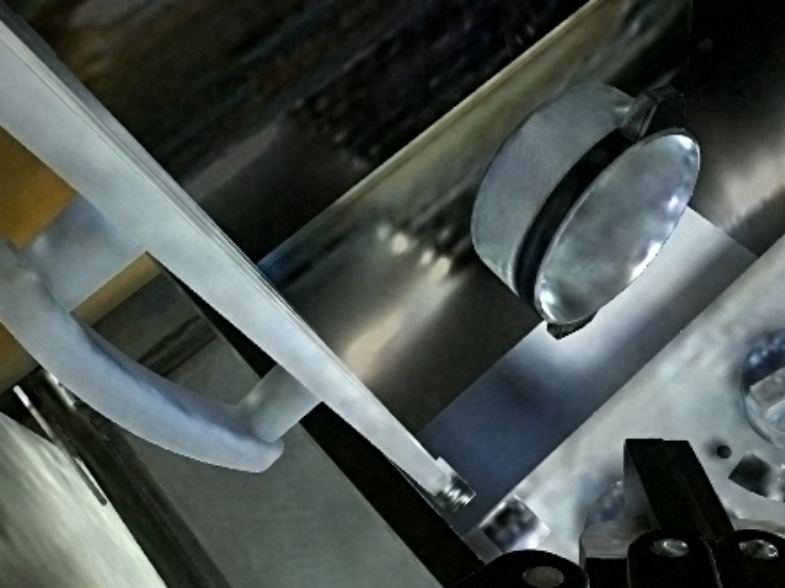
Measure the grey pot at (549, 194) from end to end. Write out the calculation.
True span ≈ 12.8 cm
Edges: (499, 278), (683, 94)
Apparent span = √((683 - 499)² + (278 - 94)²) = 260 px
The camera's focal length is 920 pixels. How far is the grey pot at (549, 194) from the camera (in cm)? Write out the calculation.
Depth = focal length · true span / apparent span = 920 · 12.8 / 260 = 45.3 cm
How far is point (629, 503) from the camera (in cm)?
16.4
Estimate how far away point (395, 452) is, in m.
0.250
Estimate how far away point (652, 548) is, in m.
0.123
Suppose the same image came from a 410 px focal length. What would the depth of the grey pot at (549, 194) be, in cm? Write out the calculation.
Depth = focal length · true span / apparent span = 410 · 12.8 / 260 = 20.2 cm
